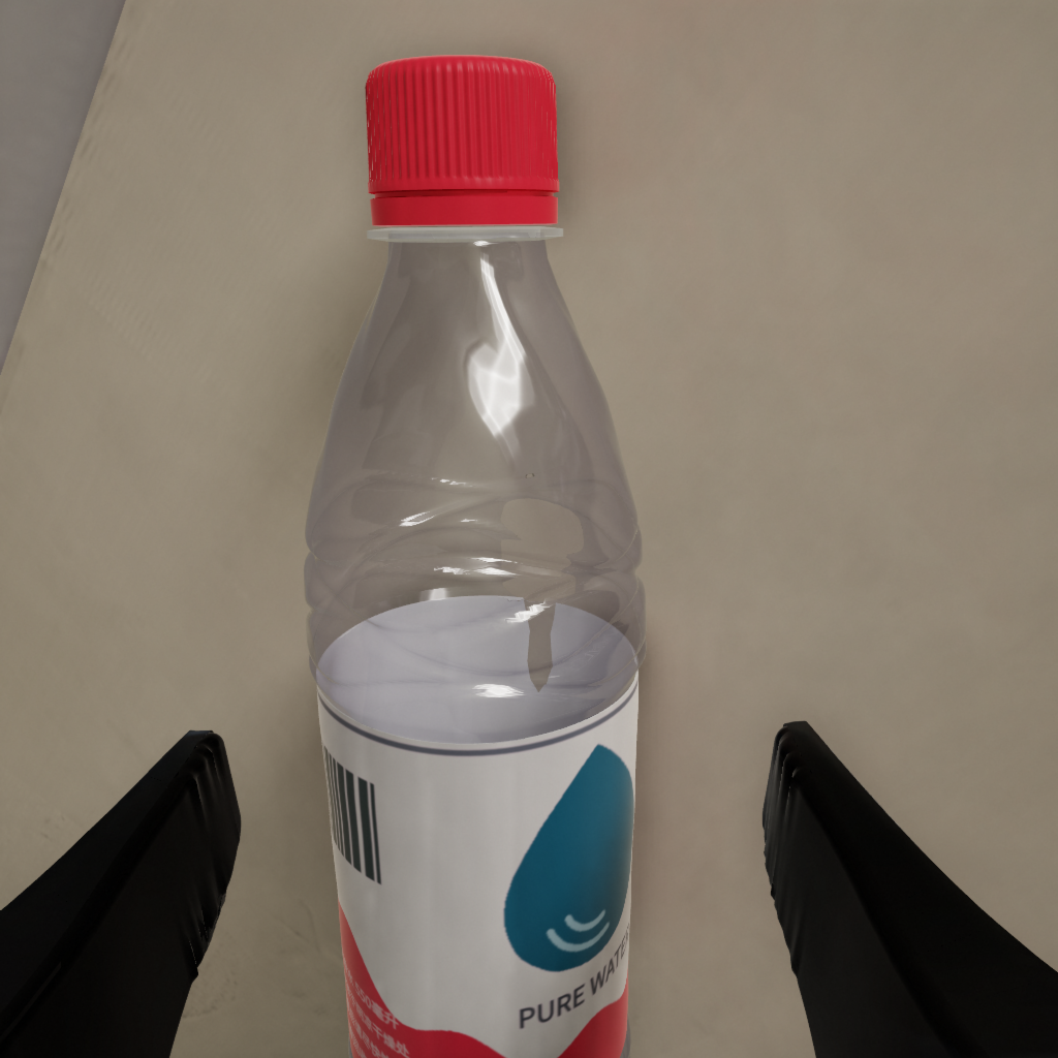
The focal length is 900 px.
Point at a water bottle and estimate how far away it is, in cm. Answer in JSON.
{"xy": [459, 600], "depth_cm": 13.7}
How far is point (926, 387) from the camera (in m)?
0.156
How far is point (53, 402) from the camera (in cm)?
23.9
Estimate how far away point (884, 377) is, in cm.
15.8
